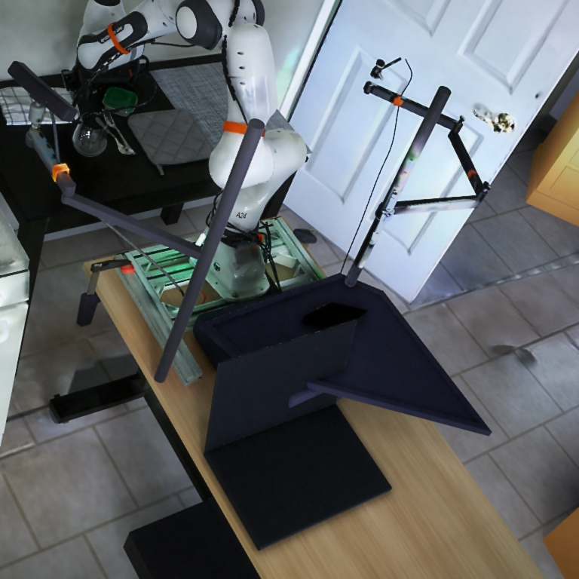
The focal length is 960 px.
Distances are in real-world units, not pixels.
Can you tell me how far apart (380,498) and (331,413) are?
0.230m

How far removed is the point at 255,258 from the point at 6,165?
2.279 ft

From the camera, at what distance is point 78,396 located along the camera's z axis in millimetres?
2819

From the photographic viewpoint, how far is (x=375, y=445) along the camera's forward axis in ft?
7.495

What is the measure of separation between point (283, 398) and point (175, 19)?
90.6 cm

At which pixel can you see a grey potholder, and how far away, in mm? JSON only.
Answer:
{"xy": [167, 130], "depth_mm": 2746}

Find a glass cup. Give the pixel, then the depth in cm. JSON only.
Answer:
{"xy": [90, 128], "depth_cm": 249.7}

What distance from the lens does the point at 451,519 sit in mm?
2217

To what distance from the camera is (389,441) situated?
2306 millimetres

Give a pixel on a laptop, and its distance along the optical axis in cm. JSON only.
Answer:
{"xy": [268, 478], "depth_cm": 210.6}

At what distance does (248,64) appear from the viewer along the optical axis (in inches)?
82.32

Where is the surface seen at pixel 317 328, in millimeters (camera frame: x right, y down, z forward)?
(68, 93, 2305)

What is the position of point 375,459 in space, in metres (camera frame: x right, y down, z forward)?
(0.203, 0.400, 2.258)

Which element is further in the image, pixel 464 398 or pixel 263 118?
pixel 464 398

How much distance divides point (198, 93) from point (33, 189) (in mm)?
692

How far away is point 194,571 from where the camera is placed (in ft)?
8.201

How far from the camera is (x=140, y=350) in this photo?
2240mm

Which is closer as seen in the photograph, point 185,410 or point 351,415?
point 185,410

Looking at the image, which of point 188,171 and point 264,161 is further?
point 188,171

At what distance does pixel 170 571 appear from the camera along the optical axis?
2479 millimetres
